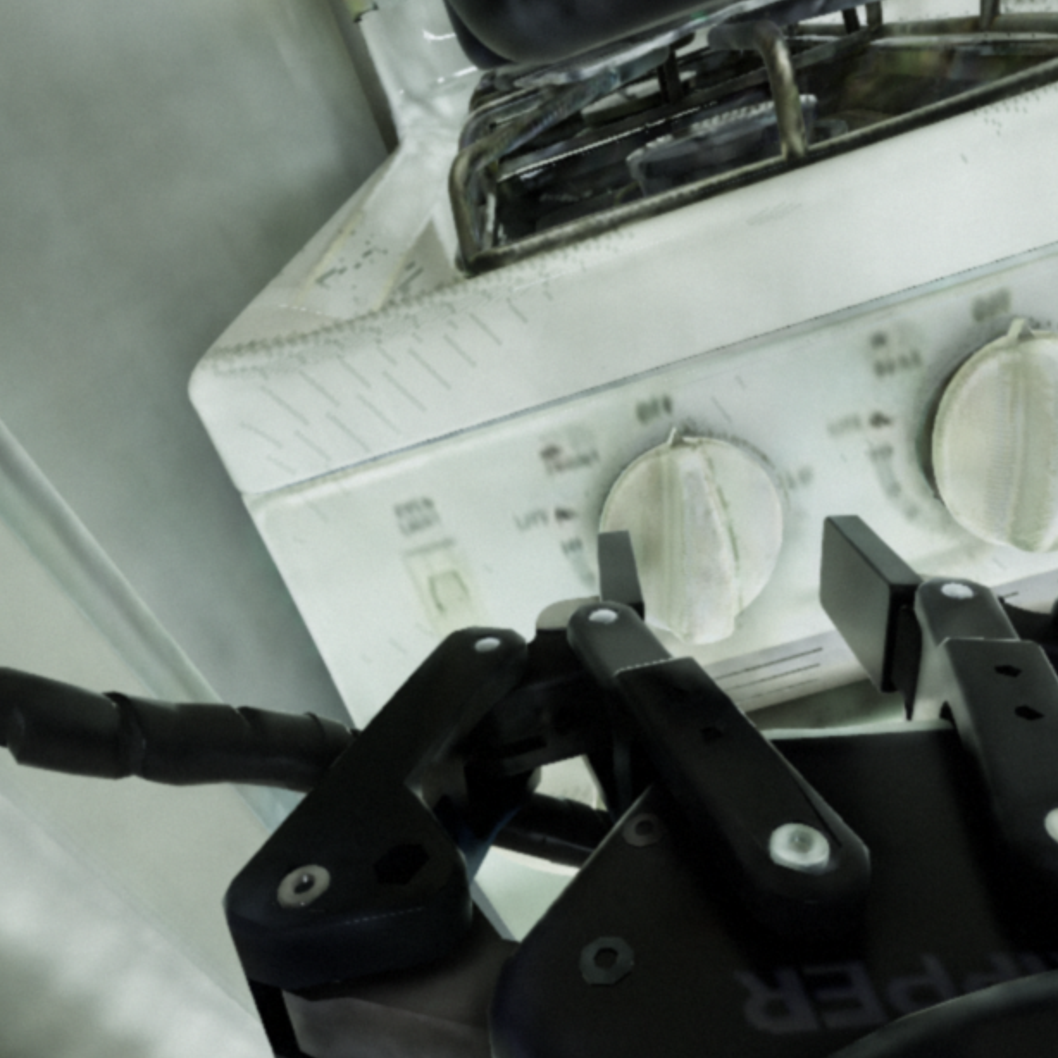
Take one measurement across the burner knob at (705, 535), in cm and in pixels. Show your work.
Physical span ≈ 5.1 cm
Edges: (610, 483), (771, 572)
Span in the image = sqrt((771 - 610)^2 + (572 - 483)^2) = 184 px
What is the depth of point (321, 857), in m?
0.079
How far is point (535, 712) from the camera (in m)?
0.117
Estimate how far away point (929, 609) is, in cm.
11.6
